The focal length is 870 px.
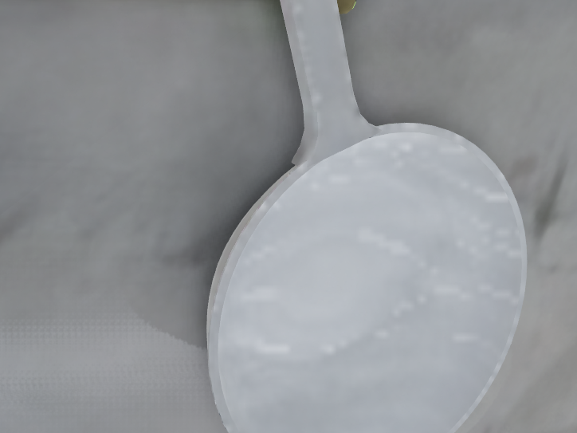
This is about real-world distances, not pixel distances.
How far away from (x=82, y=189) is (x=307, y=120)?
63 mm

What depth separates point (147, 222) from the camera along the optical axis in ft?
0.806

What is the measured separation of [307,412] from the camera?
28.7 centimetres

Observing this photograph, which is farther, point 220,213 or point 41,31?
point 220,213

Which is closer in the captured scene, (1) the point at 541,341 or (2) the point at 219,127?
(2) the point at 219,127

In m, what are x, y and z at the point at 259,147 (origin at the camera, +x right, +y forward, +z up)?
(-0.009, 0.255, 0.020)

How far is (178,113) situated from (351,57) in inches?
2.26

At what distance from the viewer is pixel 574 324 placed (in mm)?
392

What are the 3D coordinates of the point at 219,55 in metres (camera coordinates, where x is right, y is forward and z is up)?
(-0.019, 0.234, 0.044)

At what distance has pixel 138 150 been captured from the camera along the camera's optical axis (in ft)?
0.767

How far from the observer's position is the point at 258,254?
268 mm

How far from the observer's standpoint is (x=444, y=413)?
0.294 m

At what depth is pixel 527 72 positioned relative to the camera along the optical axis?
0.996 feet

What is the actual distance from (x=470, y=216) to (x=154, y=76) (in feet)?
0.395

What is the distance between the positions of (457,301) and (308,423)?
0.067 meters

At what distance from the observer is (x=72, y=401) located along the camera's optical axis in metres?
0.259

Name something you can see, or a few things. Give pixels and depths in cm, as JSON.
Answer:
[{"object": "white ladle", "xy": [392, 257], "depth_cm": 29.8}]
